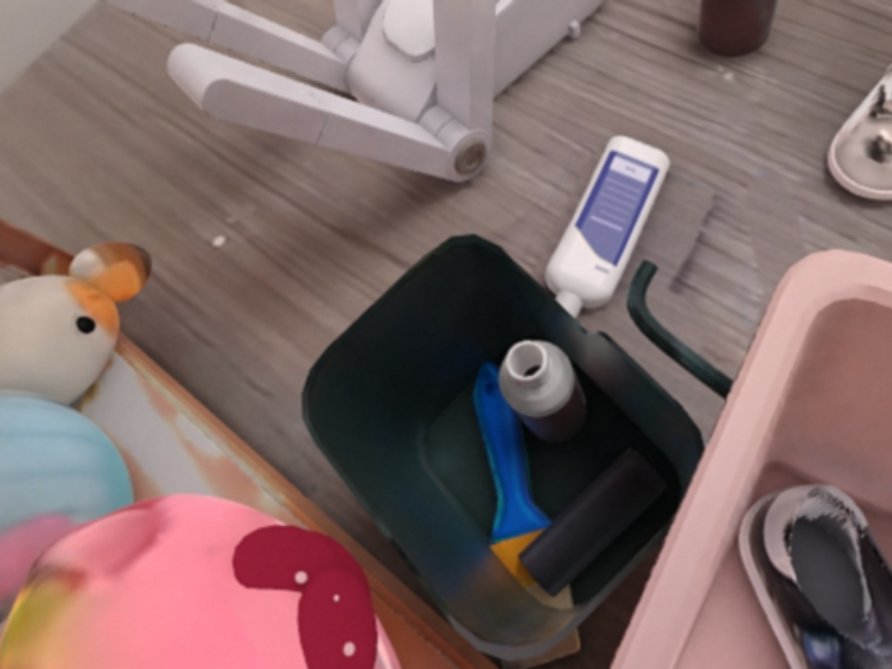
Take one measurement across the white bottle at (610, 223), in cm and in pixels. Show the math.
True size: about 4.6 cm
Edge pixels: (577, 207), (638, 237)
Size in the image = sqrt((638 - 577)^2 + (237 - 207)^2) = 68 px
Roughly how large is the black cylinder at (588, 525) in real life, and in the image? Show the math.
True size: about 8.7 cm
Edge pixels: (534, 577), (650, 466)
Size in the image = sqrt((650 - 534)^2 + (577 - 466)^2) = 161 px
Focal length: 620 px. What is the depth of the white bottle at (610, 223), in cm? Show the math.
Depth = focal length * true size / size in the image = 620 * 4.6 / 68 = 41.9 cm
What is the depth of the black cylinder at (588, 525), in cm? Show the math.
Depth = focal length * true size / size in the image = 620 * 8.7 / 161 = 33.5 cm
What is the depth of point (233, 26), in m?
0.415
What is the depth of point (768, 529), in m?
0.302
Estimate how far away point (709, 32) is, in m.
0.463
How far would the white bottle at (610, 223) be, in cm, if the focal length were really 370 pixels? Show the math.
Depth = focal length * true size / size in the image = 370 * 4.6 / 68 = 25.0 cm
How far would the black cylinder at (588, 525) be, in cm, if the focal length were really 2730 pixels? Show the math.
Depth = focal length * true size / size in the image = 2730 * 8.7 / 161 = 147.5 cm
